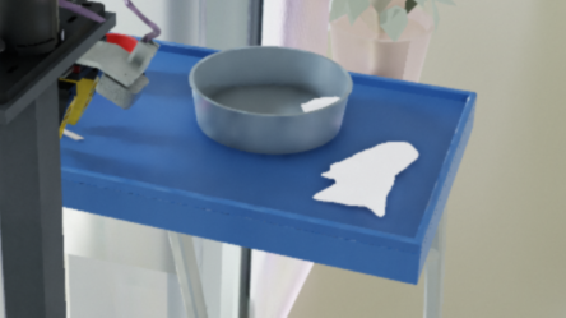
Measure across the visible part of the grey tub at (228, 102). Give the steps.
True size ≈ 16.5 cm
Edges: (193, 100), (348, 100)
Size in pixels = 348 − 193 = 155 px
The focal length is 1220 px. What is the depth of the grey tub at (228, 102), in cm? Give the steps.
Depth = focal length × true size / size in pixels = 1220 × 16.5 / 155 = 129.9 cm
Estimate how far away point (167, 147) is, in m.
1.31
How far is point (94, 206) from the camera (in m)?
1.25
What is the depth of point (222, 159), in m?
1.28
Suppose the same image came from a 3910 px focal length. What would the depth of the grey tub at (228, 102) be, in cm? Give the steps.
Depth = focal length × true size / size in pixels = 3910 × 16.5 / 155 = 416.2 cm
